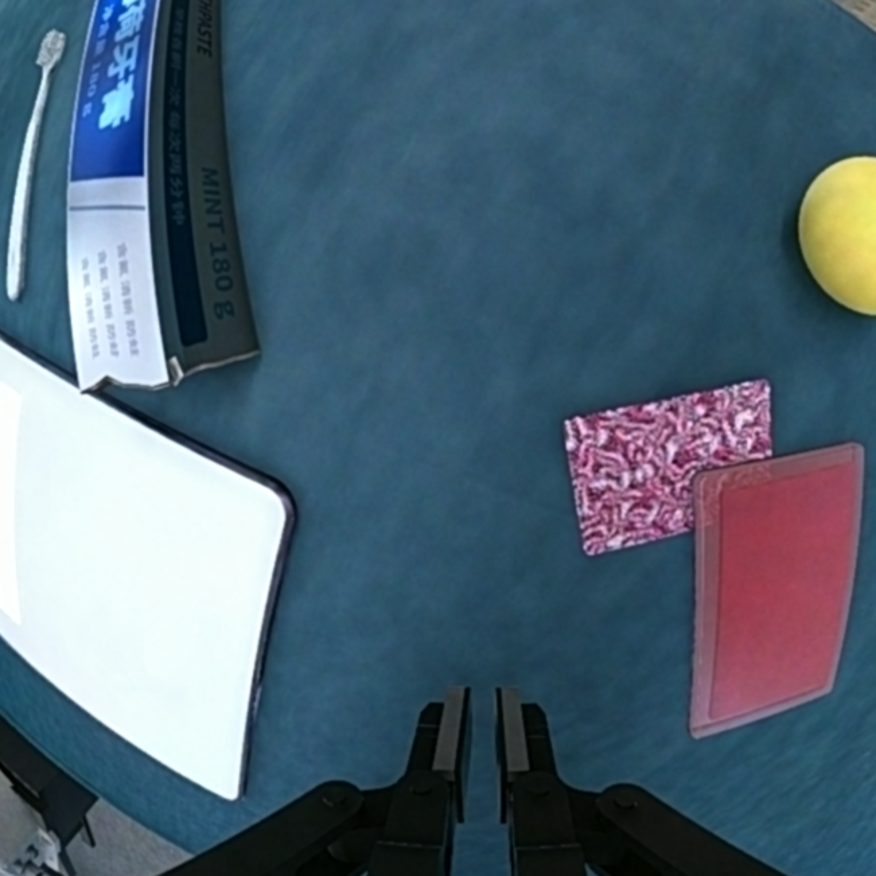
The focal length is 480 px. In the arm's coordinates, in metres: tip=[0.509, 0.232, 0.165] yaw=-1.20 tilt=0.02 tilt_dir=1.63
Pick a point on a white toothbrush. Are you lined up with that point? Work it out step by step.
White toothbrush: at (18, 222)
Where the gripper would land: (488, 619)
Gap right in the image ≈ -0.269 m
Gap up in the image ≈ 0.199 m
Image right, in the arm's axes = (cos(yaw), sin(yaw)) = (cos(-1.20), sin(-1.20)) = (0.362, -0.932)
Image up, in the arm's axes = (-sin(yaw), cos(yaw)) = (0.932, 0.362)
Move = gap right * image right + gap up * image up = -0.269 * (0.362, -0.932) + 0.199 * (0.932, 0.362) = (0.088, 0.323) m
Target = tip + move = (0.509, 0.232) + (0.088, 0.323) = (0.597, 0.555) m
Length of the move = sqrt(0.088^2 + 0.323^2) = 0.335 m
Lined up (within 0.02 m)? 0.335 >= 0.02, so no
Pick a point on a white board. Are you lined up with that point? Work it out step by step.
White board: at (132, 633)
Where the gripper would land: (488, 619)
Gap right in the image ≈ -0.187 m
Gap up in the image ≈ -0.028 m
Image right, in the arm's axes = (cos(yaw), sin(yaw)) = (cos(-1.20), sin(-1.20)) = (0.362, -0.932)
Image up, in the arm's axes = (-sin(yaw), cos(yaw)) = (0.932, 0.362)
Move = gap right * image right + gap up * image up = -0.187 * (0.362, -0.932) + (-0.028) * (0.932, 0.362) = (-0.094, 0.164) m
Target = tip + move = (0.509, 0.232) + (-0.094, 0.164) = (0.415, 0.396) m
Length of the move = sqrt((-0.094)^2 + 0.164^2) = 0.189 m
Lined up (within 0.02 m)? 0.189 >= 0.02, so no
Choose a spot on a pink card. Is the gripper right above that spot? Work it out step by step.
Pink card: at (626, 462)
Where the gripper would land: (488, 619)
Gap right in the image ≈ 0.052 m
Gap up in the image ≈ 0.066 m
Image right, in the arm's axes = (cos(yaw), sin(yaw)) = (cos(-1.20), sin(-1.20)) = (0.362, -0.932)
Image up, in the arm's axes = (-sin(yaw), cos(yaw)) = (0.932, 0.362)
Move = gap right * image right + gap up * image up = 0.052 * (0.362, -0.932) + 0.066 * (0.932, 0.362) = (0.080, -0.025) m
Target = tip + move = (0.509, 0.232) + (0.080, -0.025) = (0.589, 0.207) m
Length of the move = sqrt(0.080^2 + (-0.025)^2) = 0.084 m
Lined up (within 0.02 m)? 0.084 >= 0.02, so no
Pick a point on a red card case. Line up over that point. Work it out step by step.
Red card case: at (771, 518)
Where the gripper would land: (488, 619)
Gap right in the image ≈ 0.114 m
Gap up in the image ≈ 0.043 m
Image right, in the arm's axes = (cos(yaw), sin(yaw)) = (cos(-1.20), sin(-1.20)) = (0.362, -0.932)
Image up, in the arm's axes = (-sin(yaw), cos(yaw)) = (0.932, 0.362)
Move = gap right * image right + gap up * image up = 0.114 * (0.362, -0.932) + 0.043 * (0.932, 0.362) = (0.081, -0.091) m
Target = tip + move = (0.509, 0.232) + (0.081, -0.091) = (0.590, 0.141) m
Length of the move = sqrt(0.081^2 + (-0.091)^2) = 0.122 m
Lined up already (within 0.02 m)? 0.122 >= 0.02, so no
